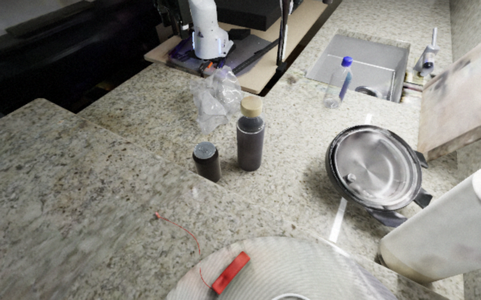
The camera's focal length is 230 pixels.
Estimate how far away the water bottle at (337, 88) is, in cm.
81.0
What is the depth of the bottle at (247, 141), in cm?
58.8
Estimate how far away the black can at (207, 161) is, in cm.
57.0
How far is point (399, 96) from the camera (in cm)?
90.5
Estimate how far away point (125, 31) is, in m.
1.807
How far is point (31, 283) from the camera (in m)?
0.382
